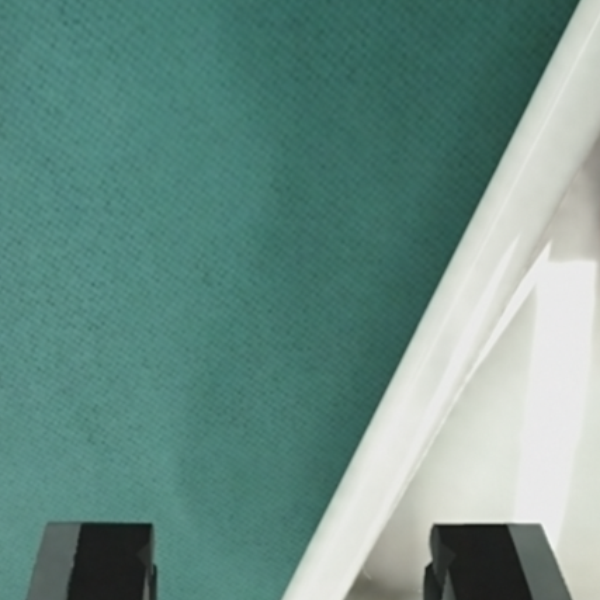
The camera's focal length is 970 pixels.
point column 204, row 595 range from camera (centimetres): 23.6
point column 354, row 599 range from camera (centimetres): 22.8
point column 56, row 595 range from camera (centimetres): 11.6
